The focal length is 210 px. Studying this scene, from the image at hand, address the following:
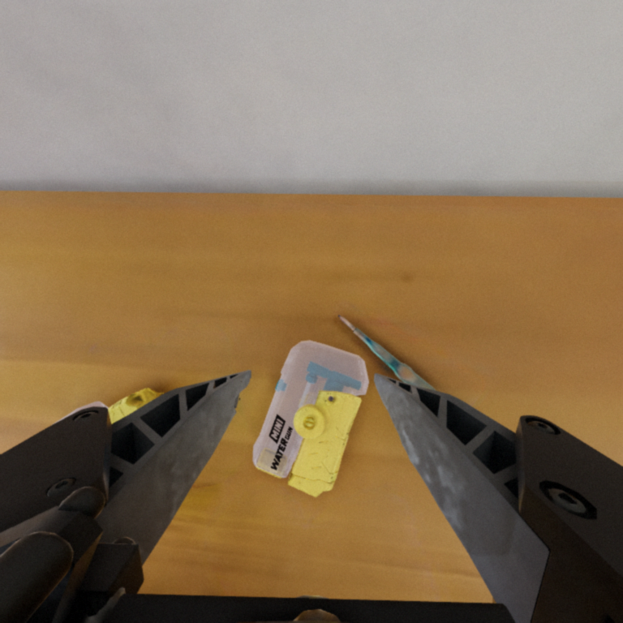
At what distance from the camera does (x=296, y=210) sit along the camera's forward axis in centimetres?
16.9

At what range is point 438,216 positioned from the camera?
162mm

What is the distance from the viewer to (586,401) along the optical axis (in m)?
0.151

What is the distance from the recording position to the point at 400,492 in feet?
0.513

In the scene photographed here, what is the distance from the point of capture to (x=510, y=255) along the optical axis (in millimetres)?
157

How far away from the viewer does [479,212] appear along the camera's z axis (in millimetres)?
160

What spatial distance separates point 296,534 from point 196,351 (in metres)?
0.163

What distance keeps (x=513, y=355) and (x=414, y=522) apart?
0.476ft

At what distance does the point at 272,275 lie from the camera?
169 mm

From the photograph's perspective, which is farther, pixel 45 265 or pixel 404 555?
pixel 45 265

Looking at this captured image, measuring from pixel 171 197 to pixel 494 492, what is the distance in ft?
0.811

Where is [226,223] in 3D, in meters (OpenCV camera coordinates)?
(-0.071, -0.074, 0.173)

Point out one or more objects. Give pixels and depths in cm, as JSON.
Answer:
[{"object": "thin teal rod", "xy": [396, 367], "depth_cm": 15.0}, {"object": "yellow water gun", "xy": [314, 442], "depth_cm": 13.7}]

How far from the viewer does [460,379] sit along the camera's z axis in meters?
0.157

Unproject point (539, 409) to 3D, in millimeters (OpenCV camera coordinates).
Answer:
(168, 72, 152)

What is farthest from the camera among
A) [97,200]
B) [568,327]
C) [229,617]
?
[97,200]

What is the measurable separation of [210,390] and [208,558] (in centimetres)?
19.2

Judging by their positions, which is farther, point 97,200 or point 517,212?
point 97,200
